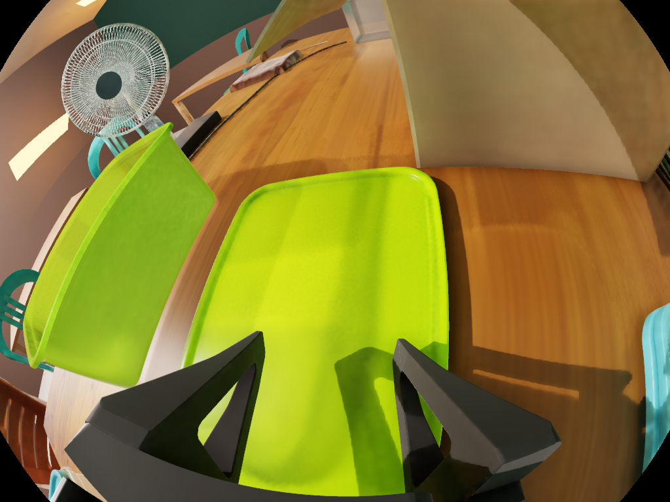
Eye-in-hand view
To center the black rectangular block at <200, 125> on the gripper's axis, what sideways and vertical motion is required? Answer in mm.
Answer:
238 mm left, then 147 mm up
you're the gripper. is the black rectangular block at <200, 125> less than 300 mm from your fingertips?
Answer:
no
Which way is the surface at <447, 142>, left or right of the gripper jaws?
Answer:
right
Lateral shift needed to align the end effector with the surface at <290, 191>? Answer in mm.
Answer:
36 mm left
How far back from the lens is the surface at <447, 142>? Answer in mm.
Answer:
~163 mm
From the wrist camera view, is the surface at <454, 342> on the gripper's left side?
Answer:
no
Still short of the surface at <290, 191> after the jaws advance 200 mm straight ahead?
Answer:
no
